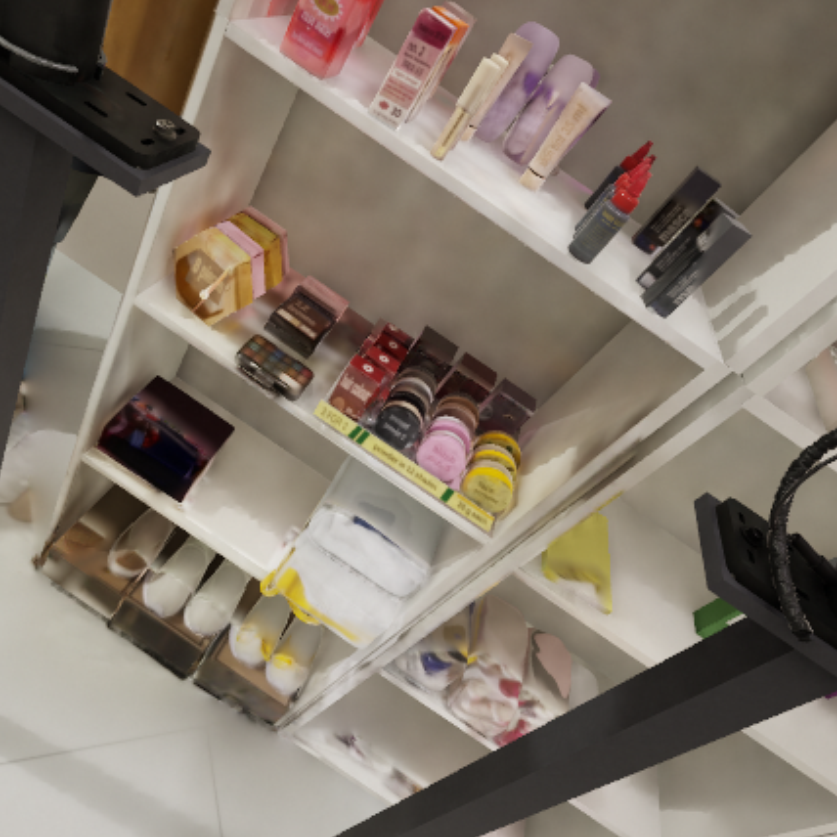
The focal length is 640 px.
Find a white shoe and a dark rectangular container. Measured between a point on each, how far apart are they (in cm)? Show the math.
White shoe: at (282, 661), depth ≈ 120.5 cm
Dark rectangular container: at (180, 446), depth ≈ 106.5 cm
Offset across the image ≈ 44.6 cm
Depth offset = 120.5 − 106.5 = 14.0 cm
Straight-line distance = √(offset across the image² + depth offset²) = √(44.6² + 14.0²) = 46.7 cm
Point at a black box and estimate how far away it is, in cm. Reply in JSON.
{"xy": [679, 276], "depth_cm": 63.2}
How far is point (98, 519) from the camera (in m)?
1.249
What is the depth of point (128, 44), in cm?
75.6
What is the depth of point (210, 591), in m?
1.223
